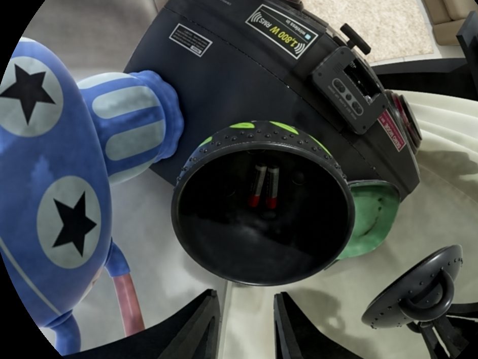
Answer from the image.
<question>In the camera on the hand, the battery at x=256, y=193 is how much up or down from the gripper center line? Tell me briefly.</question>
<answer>21 millimetres up in the wrist view.</answer>
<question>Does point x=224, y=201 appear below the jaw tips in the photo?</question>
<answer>No.</answer>
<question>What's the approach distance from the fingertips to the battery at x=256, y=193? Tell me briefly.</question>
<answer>Roughly 109 millimetres.</answer>
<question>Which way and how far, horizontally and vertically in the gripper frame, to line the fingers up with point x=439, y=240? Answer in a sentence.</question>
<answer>The gripper should go 283 millimetres right and 67 millimetres down.</answer>
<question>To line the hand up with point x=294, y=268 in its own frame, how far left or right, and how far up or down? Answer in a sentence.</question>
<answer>Shift 36 millimetres right and 37 millimetres down.</answer>
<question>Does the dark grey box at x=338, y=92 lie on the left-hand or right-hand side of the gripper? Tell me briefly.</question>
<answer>Right, as far as I can tell.</answer>
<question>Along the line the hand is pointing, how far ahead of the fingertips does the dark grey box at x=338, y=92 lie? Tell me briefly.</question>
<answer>118 millimetres from the fingertips.</answer>
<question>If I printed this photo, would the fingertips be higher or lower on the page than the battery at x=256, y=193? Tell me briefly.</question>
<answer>In the photo, the fingertips appear lower than the battery at x=256, y=193.</answer>
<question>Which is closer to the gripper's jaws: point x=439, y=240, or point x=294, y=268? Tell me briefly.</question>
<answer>Should be point x=294, y=268.</answer>
